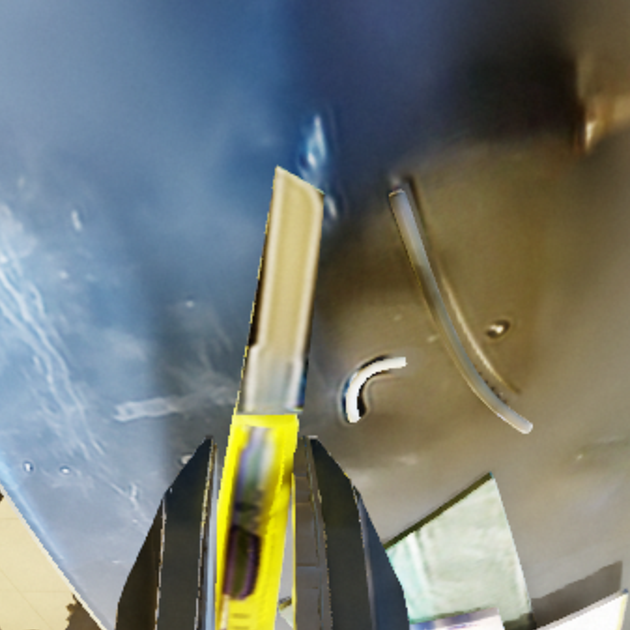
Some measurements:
Is the spot at (180, 574) located more distant from the camera compared to the yellow utility knife at pixel (255, 556)?
(A) No (B) Yes
A

What depth would a depth sensor at the camera report for the spot at (475, 612)?
(A) 49.2 cm (B) 23.0 cm (C) 10.8 cm
B

How far does the spot at (251, 473) lie from the point of view of this shot?
(A) 11.6 cm (B) 19.3 cm
A

What's the camera's distance to the spot at (247, 621)?
(A) 32.1 cm (B) 48.6 cm (C) 14.0 cm (D) 21.2 cm
C

How far are the spot at (251, 473) and the yellow utility knife at pixel (255, 556) from each other?
(A) 2.7 cm (B) 1.3 cm
A

What's the distance between the spot at (247, 621) and the spot at (270, 236)?
(A) 5.1 cm (B) 3.5 cm (C) 10.6 cm (D) 7.3 cm
C

Is the camera more than 4.7 cm away from the spot at (135, 591)?
(A) Yes (B) No
A

